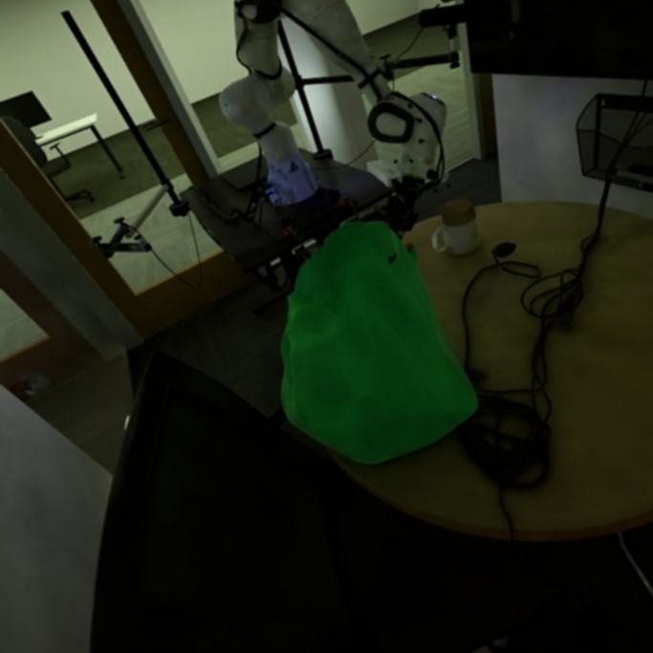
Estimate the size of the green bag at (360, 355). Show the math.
True span ≈ 34.5 cm
Edges: (317, 251), (401, 455)
Apparent span = √((401 − 317)² + (455 − 251)²) = 221 px
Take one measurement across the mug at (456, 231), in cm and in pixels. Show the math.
True span ≈ 13.6 cm
Edges: (456, 199), (456, 254)
Apparent span = 254 − 199 = 55 px
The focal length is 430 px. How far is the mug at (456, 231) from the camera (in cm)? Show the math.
Distance from the camera = focal length × true span ÷ apparent span = 430 × 13.6 ÷ 55 = 106.3 cm
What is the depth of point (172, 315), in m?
2.528
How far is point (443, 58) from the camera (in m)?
1.183
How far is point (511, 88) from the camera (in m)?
1.391
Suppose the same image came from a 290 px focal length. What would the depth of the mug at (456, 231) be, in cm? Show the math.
Distance from the camera = focal length × true span ÷ apparent span = 290 × 13.6 ÷ 55 = 71.7 cm
